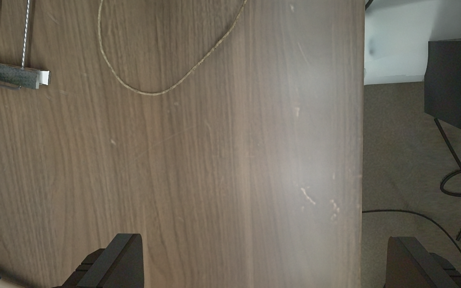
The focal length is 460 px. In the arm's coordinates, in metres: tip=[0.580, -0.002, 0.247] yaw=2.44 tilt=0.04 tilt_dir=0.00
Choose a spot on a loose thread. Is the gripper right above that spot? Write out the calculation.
Loose thread: pixel (101, 1)
Spot straight below the gripper: (269, 118)
Gap right in the picture ≈ -0.150 m
Gap up in the picture ≈ 0.105 m
Picture right, in the arm's axes = (cos(yaw), sin(yaw)) = (cos(2.44), sin(2.44)) = (-0.764, 0.645)
Picture up, in the arm's axes = (-sin(yaw), cos(yaw)) = (-0.645, -0.764)
Move = gap right * picture right + gap up * picture up = -0.150 * (-0.764, 0.645) + 0.105 * (-0.645, -0.764) = (0.047, -0.177) m
New position = tip + move = (0.580, -0.002) + (0.047, -0.177) = (0.627, -0.179) m
Length of the move = sqrt(0.047^2 + (-0.177)^2) = 0.183 m
Lined up (within 0.02 m)? 0.183 >= 0.02, so no
